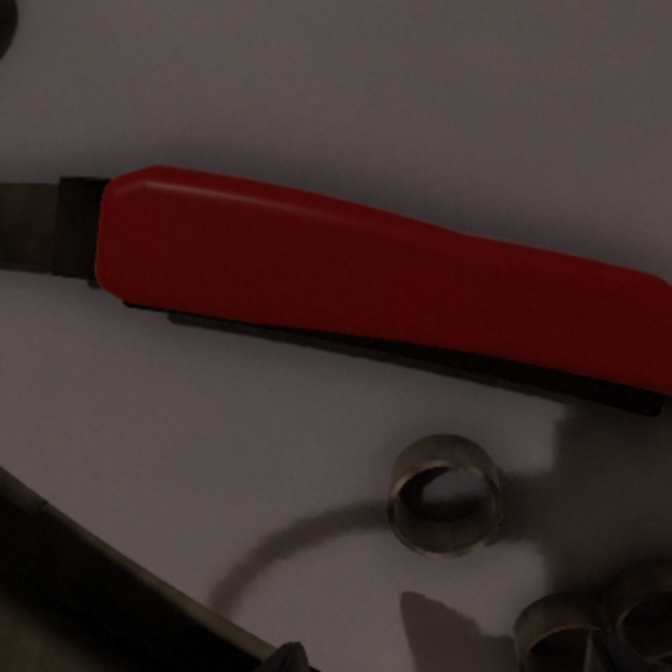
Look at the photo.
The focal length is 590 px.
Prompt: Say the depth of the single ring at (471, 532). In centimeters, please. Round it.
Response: 13 cm.

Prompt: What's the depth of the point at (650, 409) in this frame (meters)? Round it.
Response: 0.11 m.

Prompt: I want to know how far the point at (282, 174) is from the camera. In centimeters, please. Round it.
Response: 12 cm.

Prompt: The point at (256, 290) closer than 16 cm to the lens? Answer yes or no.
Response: Yes.

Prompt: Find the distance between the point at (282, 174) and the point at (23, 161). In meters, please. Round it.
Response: 0.07 m.

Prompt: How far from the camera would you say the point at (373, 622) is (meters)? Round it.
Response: 0.15 m.

